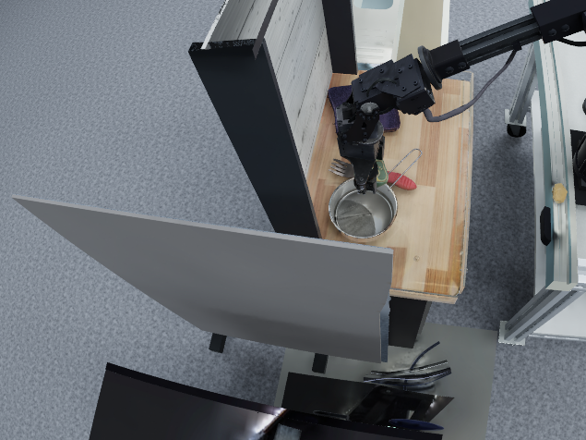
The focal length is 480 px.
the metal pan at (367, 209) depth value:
69 cm
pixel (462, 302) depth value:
111 cm
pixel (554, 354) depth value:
101 cm
